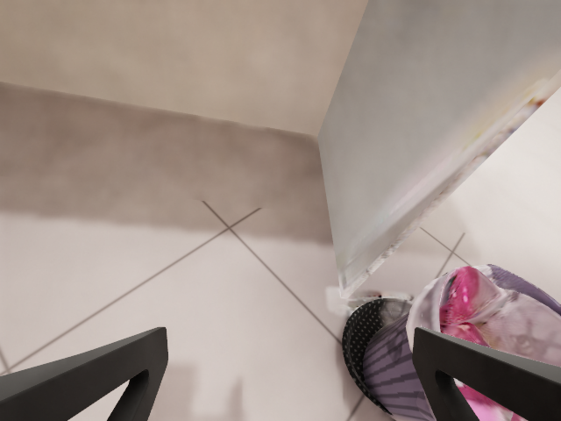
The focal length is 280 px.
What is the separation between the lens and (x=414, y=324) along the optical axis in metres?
0.33

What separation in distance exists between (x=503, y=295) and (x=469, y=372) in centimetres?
40.8

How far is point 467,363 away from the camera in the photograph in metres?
0.07

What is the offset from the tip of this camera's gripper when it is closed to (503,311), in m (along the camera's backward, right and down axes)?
(-0.318, 0.332, 0.104)

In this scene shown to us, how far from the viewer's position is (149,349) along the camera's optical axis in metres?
0.09

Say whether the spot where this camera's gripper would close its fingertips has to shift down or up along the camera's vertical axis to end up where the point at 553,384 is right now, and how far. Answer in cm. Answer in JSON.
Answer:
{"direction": "up", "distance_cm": 1.7}

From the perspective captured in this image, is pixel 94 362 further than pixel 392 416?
No

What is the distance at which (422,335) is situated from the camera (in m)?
0.10

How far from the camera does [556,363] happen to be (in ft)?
1.27

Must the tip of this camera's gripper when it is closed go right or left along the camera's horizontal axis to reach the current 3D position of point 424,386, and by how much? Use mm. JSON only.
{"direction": "right", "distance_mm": 45}

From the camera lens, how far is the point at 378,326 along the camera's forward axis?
58.1 centimetres

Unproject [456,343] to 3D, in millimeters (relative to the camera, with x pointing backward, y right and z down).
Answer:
(-77, 49, 37)

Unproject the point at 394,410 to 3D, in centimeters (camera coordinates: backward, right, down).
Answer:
(-44.1, 18.1, 31.5)

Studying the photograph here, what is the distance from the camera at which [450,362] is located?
3.12 inches

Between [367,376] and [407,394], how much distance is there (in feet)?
0.45

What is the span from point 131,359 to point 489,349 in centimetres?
9.5

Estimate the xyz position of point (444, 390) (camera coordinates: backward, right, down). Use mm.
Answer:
(-84, 50, 55)

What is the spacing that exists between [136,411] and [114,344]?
2.2cm

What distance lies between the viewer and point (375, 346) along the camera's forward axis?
0.49 metres

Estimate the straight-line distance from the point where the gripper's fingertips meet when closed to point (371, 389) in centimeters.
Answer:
49.7

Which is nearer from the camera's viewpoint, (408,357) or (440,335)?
(440,335)

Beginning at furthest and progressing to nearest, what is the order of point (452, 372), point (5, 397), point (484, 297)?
point (484, 297), point (452, 372), point (5, 397)

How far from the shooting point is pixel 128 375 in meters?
0.08

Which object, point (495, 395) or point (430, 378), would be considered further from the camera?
point (430, 378)

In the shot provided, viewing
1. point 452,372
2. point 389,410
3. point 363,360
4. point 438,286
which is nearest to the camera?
point 452,372
